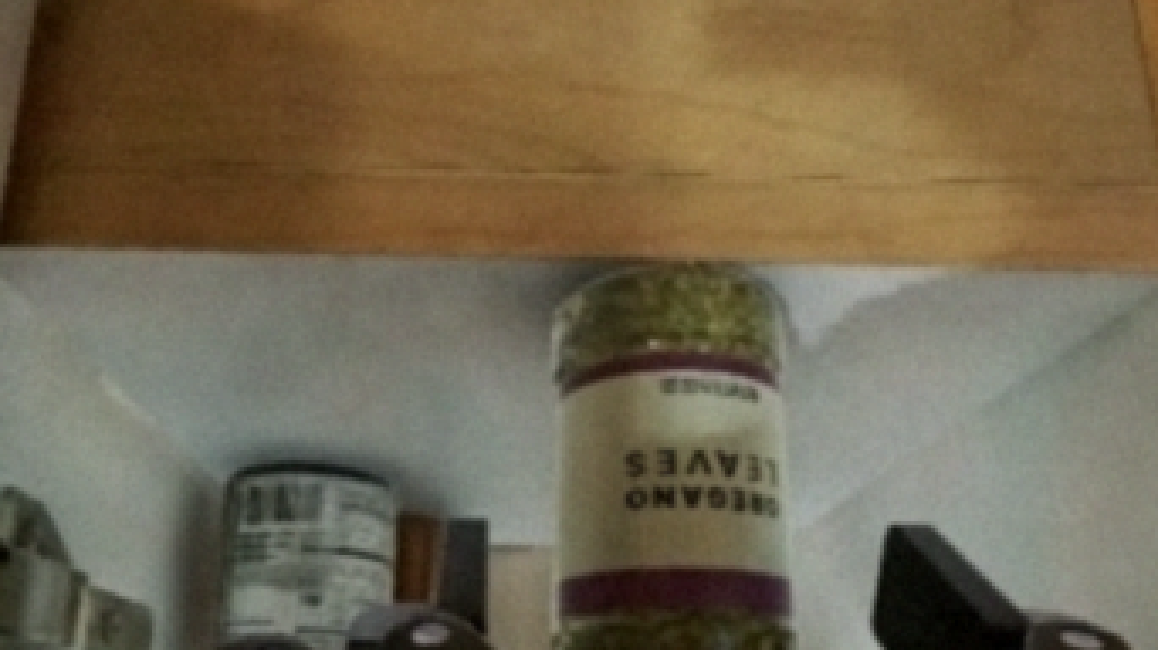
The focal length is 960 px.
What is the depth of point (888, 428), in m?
0.269
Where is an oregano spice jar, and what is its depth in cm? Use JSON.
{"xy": [672, 509], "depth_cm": 16.4}
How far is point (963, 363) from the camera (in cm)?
22.3
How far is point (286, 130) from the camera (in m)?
0.183
